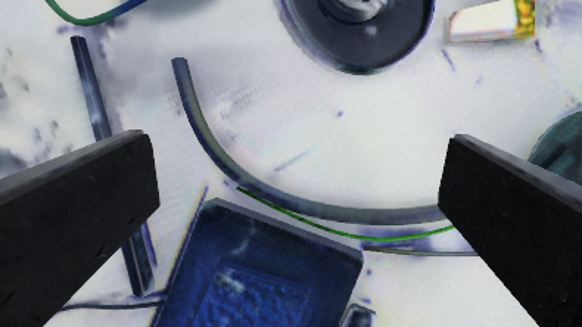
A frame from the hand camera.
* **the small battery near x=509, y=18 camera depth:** 5.2 in
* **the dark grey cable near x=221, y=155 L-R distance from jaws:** Left 1.7 in
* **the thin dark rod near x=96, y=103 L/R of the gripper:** Left
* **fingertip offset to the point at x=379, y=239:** Right 1.5 in, down 2.2 in, forward 1.5 in
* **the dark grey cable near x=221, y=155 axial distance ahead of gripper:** 2.2 in
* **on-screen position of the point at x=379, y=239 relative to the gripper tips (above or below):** Below
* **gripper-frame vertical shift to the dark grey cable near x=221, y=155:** Down 0.7 in
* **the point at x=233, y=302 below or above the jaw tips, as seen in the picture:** Below
